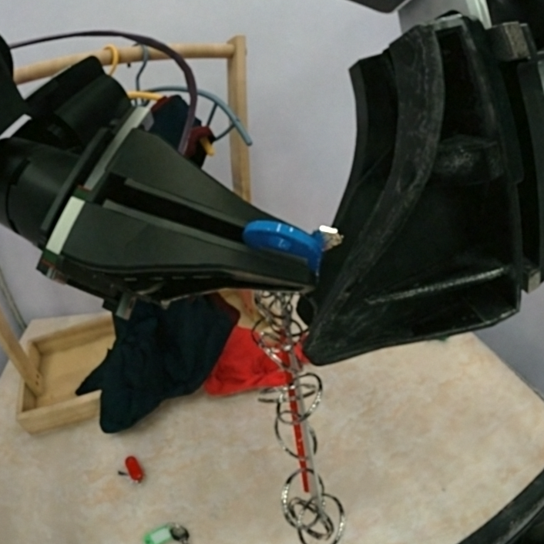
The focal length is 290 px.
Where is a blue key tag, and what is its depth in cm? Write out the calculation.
Pixel: (309, 253)
Edges: (245, 226), (320, 258)
Size in pixels = sqrt((320 - 245)^2 + (258 - 226)^2) = 82 px
Actual size: about 2.1 cm
Distance = focal length * actual size / size in pixels = 290 * 2.1 / 82 = 7.4 cm
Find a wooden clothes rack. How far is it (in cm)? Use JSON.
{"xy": [68, 349], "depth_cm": 50.8}
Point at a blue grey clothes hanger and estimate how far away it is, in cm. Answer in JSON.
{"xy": [206, 95], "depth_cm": 31.6}
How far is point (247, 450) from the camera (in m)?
0.360
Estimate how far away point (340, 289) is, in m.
0.093
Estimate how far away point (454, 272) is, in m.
0.086
